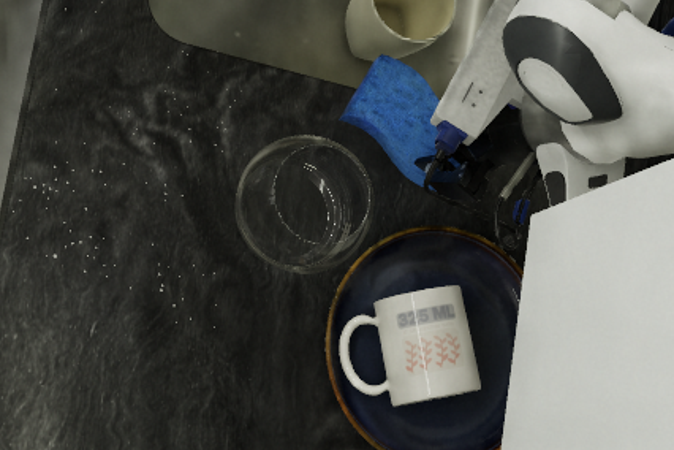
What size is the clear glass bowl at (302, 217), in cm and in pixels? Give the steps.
Physical span: about 12.0 cm
Opposite edges: (282, 269), (326, 139)
Span in pixels = sqrt((326 - 282)^2 + (269 - 139)^2) = 137 px
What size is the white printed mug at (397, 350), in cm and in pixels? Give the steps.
Physical span: about 12.0 cm
Opposite edges: (340, 362), (471, 336)
Span in pixels = sqrt((471 - 340)^2 + (362 - 336)^2) = 134 px
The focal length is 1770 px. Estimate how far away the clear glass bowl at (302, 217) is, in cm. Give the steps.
Depth = focal length * physical span / span in pixels = 1770 * 12.0 / 137 = 155.0 cm
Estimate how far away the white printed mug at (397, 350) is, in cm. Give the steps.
Depth = focal length * physical span / span in pixels = 1770 * 12.0 / 134 = 158.5 cm
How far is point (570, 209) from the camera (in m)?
1.150
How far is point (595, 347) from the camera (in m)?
1.074
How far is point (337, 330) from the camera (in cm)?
160.5
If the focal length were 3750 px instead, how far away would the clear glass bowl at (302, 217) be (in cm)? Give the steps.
Depth = focal length * physical span / span in pixels = 3750 * 12.0 / 137 = 328.5 cm
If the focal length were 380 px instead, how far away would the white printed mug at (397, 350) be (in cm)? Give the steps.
Depth = focal length * physical span / span in pixels = 380 * 12.0 / 134 = 34.0 cm
